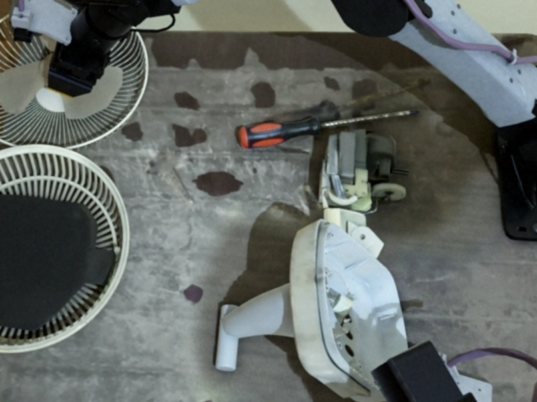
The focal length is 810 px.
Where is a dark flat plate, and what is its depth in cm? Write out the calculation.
Pixel: (32, 242)
Edge pixels: (18, 328), (37, 197)
Size in pixels = √((37 - 18)² + (328 - 197)²) = 132 px
True size ≈ 16.0 cm
Distance = focal length × true size / size in pixels = 810 × 16.0 / 132 = 98.2 cm
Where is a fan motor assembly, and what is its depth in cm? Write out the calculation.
Pixel: (361, 154)
Edge pixels: (319, 183), (400, 199)
Size in pixels = √((400 - 319)² + (199 - 183)²) = 83 px
True size ≈ 10.1 cm
Distance = focal length × true size / size in pixels = 810 × 10.1 / 83 = 98.6 cm
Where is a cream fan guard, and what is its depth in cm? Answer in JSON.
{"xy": [50, 339], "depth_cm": 85.8}
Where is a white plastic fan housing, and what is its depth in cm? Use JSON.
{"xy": [354, 281], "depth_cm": 91.7}
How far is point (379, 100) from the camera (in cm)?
105.3
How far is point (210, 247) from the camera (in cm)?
96.4
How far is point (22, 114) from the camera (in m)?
1.078
